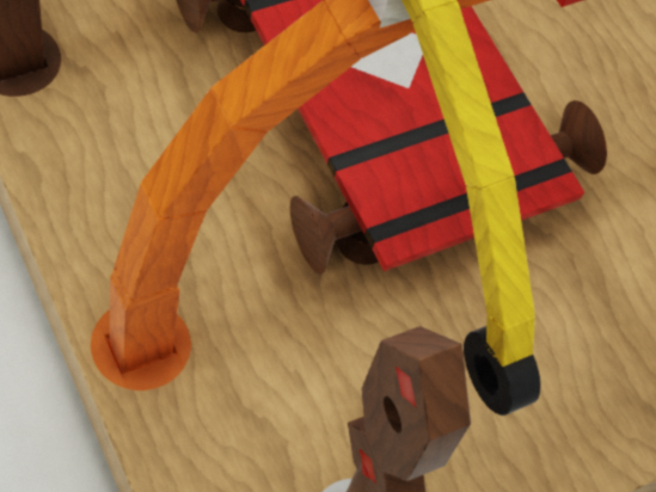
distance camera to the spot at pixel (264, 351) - 39.8 centimeters
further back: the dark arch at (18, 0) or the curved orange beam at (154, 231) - the dark arch
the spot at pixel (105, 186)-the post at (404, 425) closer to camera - the post at (404, 425)
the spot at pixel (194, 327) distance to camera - 39.8 centimeters
